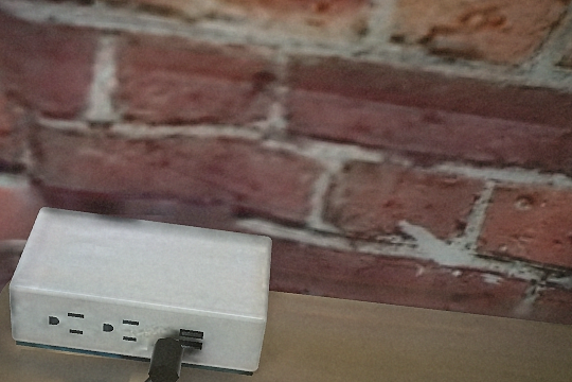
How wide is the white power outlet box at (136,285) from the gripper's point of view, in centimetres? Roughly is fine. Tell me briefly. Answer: I'd put it at 8 cm.
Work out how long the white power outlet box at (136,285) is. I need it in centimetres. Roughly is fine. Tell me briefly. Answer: 14 cm, roughly.
